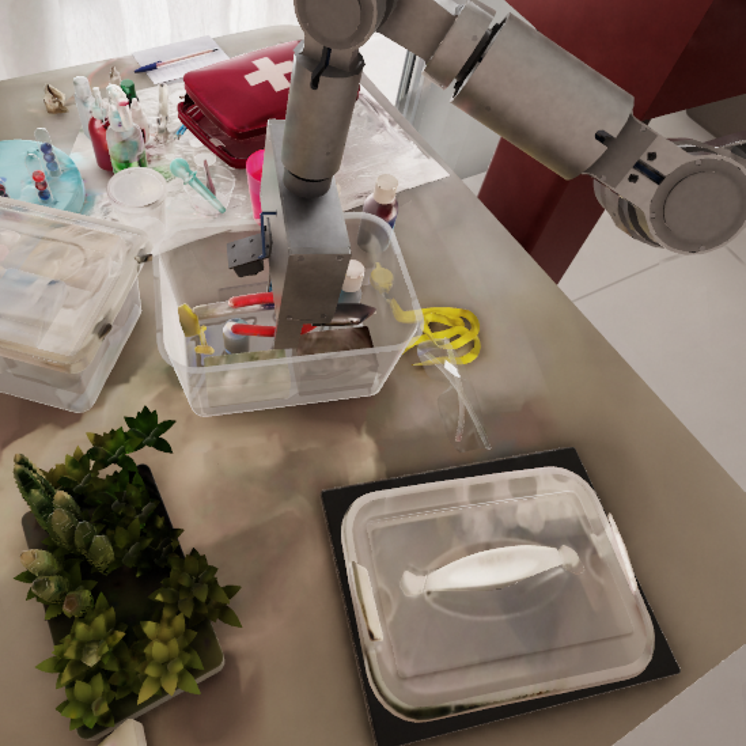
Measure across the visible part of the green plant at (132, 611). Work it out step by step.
True span ~ 20.0 cm
Edge pixels: (71, 456), (167, 700)
Span in the image = sqrt((167 - 71)**2 + (700 - 456)**2) = 262 px
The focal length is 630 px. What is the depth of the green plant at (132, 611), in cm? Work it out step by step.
Distance = focal length * true span / span in the image = 630 * 20.0 / 262 = 48.1 cm
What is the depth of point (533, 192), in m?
0.87
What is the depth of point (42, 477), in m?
0.50
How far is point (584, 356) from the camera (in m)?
0.74
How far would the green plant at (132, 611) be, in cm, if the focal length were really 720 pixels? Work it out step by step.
Distance = focal length * true span / span in the image = 720 * 20.0 / 262 = 55.0 cm
